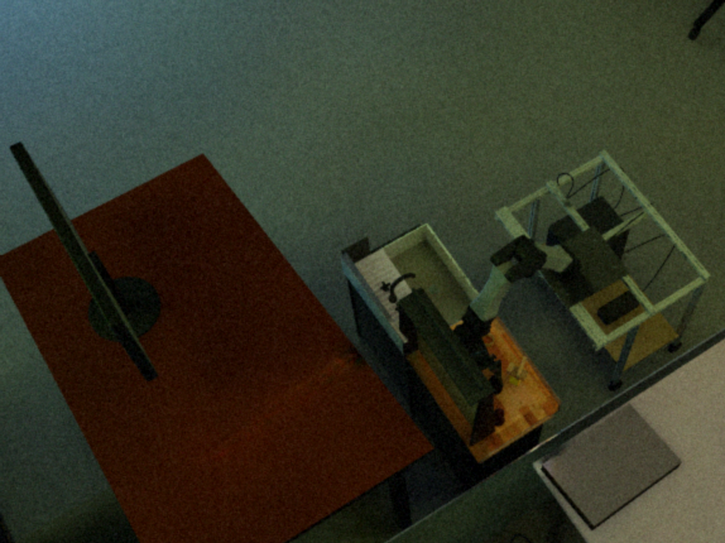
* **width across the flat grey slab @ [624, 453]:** 0.7 feet.
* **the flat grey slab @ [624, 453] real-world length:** 1.0 feet.
